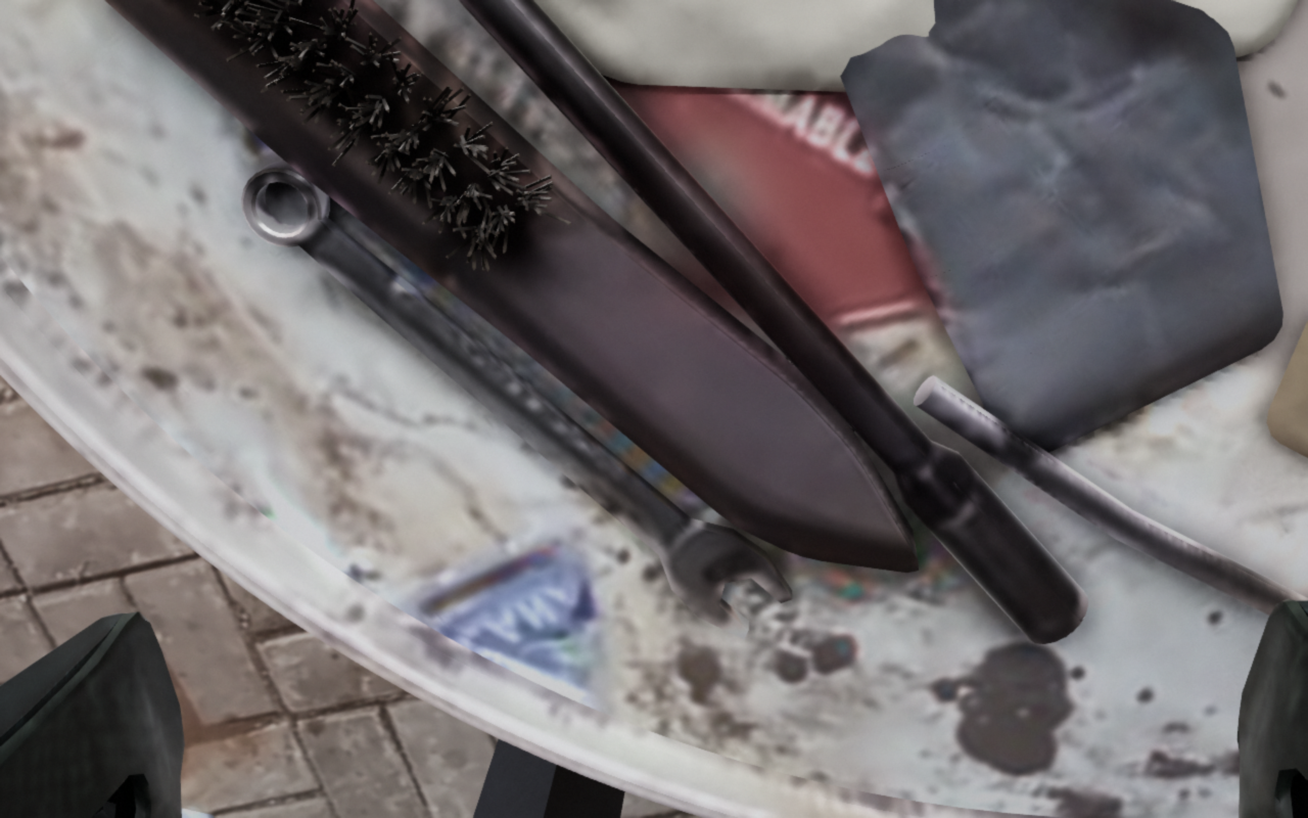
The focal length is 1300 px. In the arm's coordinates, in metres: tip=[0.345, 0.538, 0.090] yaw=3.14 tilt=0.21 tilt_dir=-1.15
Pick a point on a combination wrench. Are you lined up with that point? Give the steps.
Combination wrench: pixel (683, 542)
Spot straight below the gripper: (753, 168)
Offset right in the picture ≈ -0.014 m
Offset up in the picture ≈ -0.080 m
Picture right, in the arm's axes = (cos(yaw), sin(yaw)) = (cos(3.14), sin(3.14)) = (-1.000, 0.002)
Picture up, in the arm's axes = (-sin(yaw), cos(yaw)) = (-0.002, -1.000)
Move = offset right · picture right + offset up · picture up = -0.014 · (-1.000, 0.002) + (-0.080) · (-0.002, -1.000) = (0.014, 0.080) m
Goal = tip + move = (0.345, 0.538) + (0.014, 0.080) = (0.359, 0.618) m
Distance to move = √(0.014² + 0.080²) = 0.081 m
Lined up (within 0.02 m)? 0.081 ≥ 0.02, so no
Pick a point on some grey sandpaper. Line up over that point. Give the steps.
Grey sandpaper: pixel (1014, 207)
Spot straight below the gripper: (753, 168)
Offset right in the picture ≈ 0.048 m
Offset up in the picture ≈ -0.006 m
Picture right, in the arm's axes = (cos(yaw), sin(yaw)) = (cos(3.14), sin(3.14)) = (-1.000, 0.002)
Picture up, in the arm's axes = (-sin(yaw), cos(yaw)) = (-0.002, -1.000)
Move = offset right · picture right + offset up · picture up = 0.048 · (-1.000, 0.002) + (-0.006) · (-0.002, -1.000) = (-0.048, 0.006) m
Goal = tip + move = (0.345, 0.538) + (-0.048, 0.006) = (0.297, 0.544) m
Distance to move = √((-0.048)² + 0.006²) = 0.048 m
Lined up before the move (within 0.02 m)? 0.048 ≥ 0.02, so no
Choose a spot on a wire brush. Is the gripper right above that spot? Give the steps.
Wire brush: pixel (586, 324)
Spot straight below the gripper: (753, 168)
Offset right in the picture ≈ -0.032 m
Offset up in the picture ≈ -0.027 m
Picture right, in the arm's axes = (cos(yaw), sin(yaw)) = (cos(3.14), sin(3.14)) = (-1.000, 0.002)
Picture up, in the arm's axes = (-sin(yaw), cos(yaw)) = (-0.002, -1.000)
Move = offset right · picture right + offset up · picture up = -0.032 · (-1.000, 0.002) + (-0.027) · (-0.002, -1.000) = (0.032, 0.027) m
Goal = tip + move = (0.345, 0.538) + (0.032, 0.027) = (0.377, 0.565) m
Distance to move = √(0.032² + 0.027²) = 0.042 m
Lined up (within 0.02 m)? 0.042 ≥ 0.02, so no
